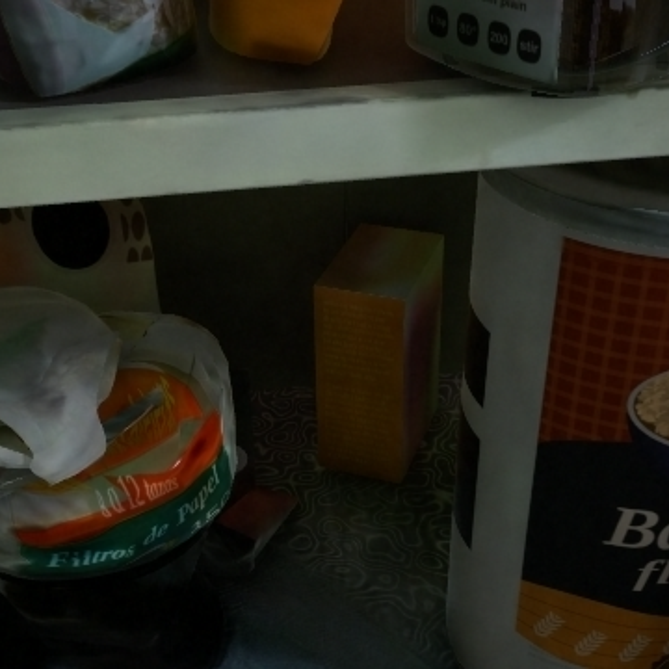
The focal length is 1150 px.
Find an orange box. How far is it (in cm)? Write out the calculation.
Position in the image: (378, 396)
Edges: (371, 477), (380, 225)
Span in pixels = sqrt((380 - 371)^2 + (477 - 225)^2) = 252 px
Physical span: about 13.9 cm
Depth = focal length * physical span / span in pixels = 1150 * 13.9 / 252 = 63.4 cm
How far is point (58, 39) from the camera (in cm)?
29.9
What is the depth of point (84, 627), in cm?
49.3
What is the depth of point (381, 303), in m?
0.57
